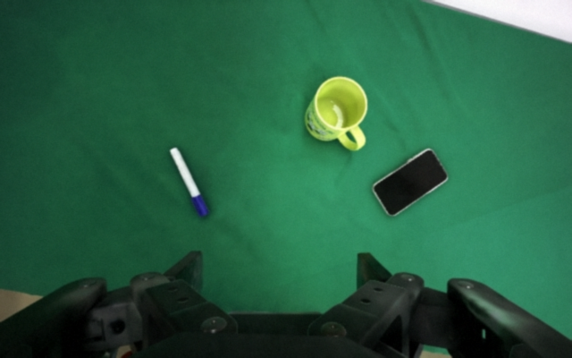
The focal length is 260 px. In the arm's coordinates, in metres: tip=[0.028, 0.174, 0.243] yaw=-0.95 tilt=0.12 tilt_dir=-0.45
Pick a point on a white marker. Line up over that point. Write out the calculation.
White marker: pixel (176, 159)
Going straight down, the gripper lands at: (265, 214)
Offset right in the image ≈ -0.157 m
Offset up in the image ≈ 0.098 m
Image right, in the arm's axes = (cos(yaw), sin(yaw)) = (cos(-0.95), sin(-0.95)) = (0.582, -0.813)
Image up, in the arm's axes = (-sin(yaw), cos(yaw)) = (0.813, 0.582)
Move = offset right × image right + offset up × image up = -0.157 × (0.582, -0.813) + 0.098 × (0.813, 0.582) = (-0.012, 0.185) m
Goal = tip + move = (0.028, 0.174) + (-0.012, 0.185) = (0.016, 0.359) m
Length of the move = √((-0.012)² + 0.185²) = 0.185 m
Lined up already (within 0.02 m)? 0.185 ≥ 0.02, so no
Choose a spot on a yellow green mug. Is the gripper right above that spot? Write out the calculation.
Yellow green mug: pixel (345, 108)
Going straight down, the gripper lands at: (265, 214)
Offset right in the image ≈ 0.151 m
Offset up in the image ≈ 0.199 m
Image right, in the arm's axes = (cos(yaw), sin(yaw)) = (cos(-0.95), sin(-0.95)) = (0.582, -0.813)
Image up, in the arm's axes = (-sin(yaw), cos(yaw)) = (0.813, 0.582)
Move = offset right × image right + offset up × image up = 0.151 × (0.582, -0.813) + 0.199 × (0.813, 0.582) = (0.250, -0.007) m
Goal = tip + move = (0.028, 0.174) + (0.250, -0.007) = (0.278, 0.167) m
Length of the move = √(0.250² + (-0.007)²) = 0.250 m
Lined up (within 0.02 m)? 0.250 ≥ 0.02, so no
